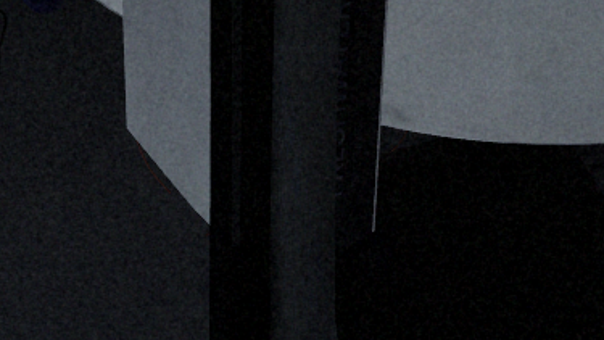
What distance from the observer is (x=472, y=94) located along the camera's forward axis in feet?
1.824

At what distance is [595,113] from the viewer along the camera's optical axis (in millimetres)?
581

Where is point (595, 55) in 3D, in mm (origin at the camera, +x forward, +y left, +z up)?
(545, -218, 86)

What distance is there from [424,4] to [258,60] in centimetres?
32.3

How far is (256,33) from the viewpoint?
7.98 inches

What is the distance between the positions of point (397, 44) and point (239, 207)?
331 mm

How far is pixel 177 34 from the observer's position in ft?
0.849

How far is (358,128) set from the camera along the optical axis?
225mm

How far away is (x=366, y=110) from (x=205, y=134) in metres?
0.054

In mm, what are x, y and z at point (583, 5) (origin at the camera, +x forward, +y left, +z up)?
(516, -199, 117)

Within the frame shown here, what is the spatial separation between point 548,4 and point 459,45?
66 millimetres

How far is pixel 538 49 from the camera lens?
536 mm

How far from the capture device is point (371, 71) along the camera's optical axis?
0.738ft

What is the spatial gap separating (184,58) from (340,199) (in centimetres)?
7.8

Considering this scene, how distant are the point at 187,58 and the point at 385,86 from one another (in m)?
0.313

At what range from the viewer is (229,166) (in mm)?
213

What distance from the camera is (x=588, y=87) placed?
1.849 ft

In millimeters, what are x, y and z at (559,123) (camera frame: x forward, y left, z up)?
(584, -206, 38)
